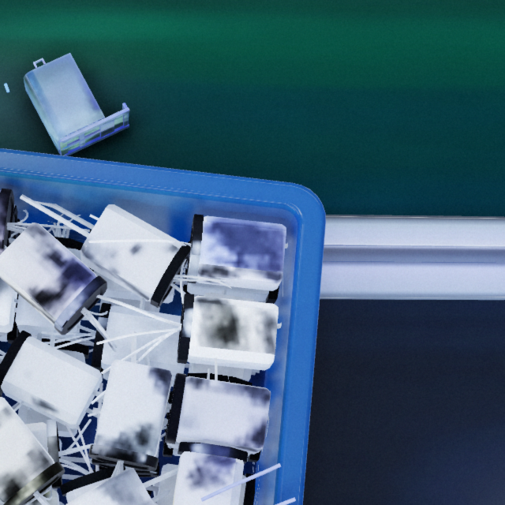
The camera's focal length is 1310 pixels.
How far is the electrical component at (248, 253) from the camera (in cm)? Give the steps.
Physical size ≈ 4.1 cm
Endpoints: (191, 247), (283, 258)
Size in pixels = sqrt((283 - 191)^2 + (258 - 247)^2) = 93 px
Distance from the camera = focal length * physical size / size in pixels = 1310 * 4.1 / 93 = 57.8 cm
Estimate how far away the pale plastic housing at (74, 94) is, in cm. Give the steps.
Physical size ≈ 4.6 cm
Endpoints: (55, 59), (99, 141)
Size in pixels = sqrt((99 - 55)^2 + (141 - 59)^2) = 93 px
Distance from the camera = focal length * physical size / size in pixels = 1310 * 4.6 / 93 = 64.8 cm
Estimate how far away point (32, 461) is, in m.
0.546
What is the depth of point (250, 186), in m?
0.577
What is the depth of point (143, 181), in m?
0.573
